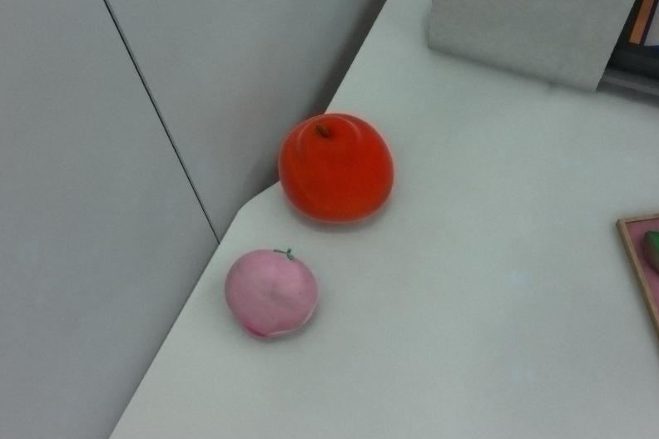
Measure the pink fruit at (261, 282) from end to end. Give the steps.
Physical size ≈ 6.5 cm
Endpoints: (238, 257), (302, 324)
Size in pixels = √((302 − 238)² + (324 − 257)²) = 93 px
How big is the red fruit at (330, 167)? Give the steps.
Physical size ≈ 8.7 cm
Endpoints: (278, 167), (393, 167)
Size in pixels = 393 − 278 = 115 px
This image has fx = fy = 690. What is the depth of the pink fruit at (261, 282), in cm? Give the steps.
Distance from the camera = focal length × physical size / size in pixels = 690 × 6.5 / 93 = 48.2 cm
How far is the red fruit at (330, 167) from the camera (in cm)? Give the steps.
Distance from the camera = focal length × physical size / size in pixels = 690 × 8.7 / 115 = 52.2 cm
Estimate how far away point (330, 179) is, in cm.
50.3
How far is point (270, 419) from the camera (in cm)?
49.4
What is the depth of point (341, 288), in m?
0.533
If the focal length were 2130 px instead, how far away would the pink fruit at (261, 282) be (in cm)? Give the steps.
Distance from the camera = focal length × physical size / size in pixels = 2130 × 6.5 / 93 = 148.9 cm
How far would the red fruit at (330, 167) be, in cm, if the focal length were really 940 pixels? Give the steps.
Distance from the camera = focal length × physical size / size in pixels = 940 × 8.7 / 115 = 71.1 cm
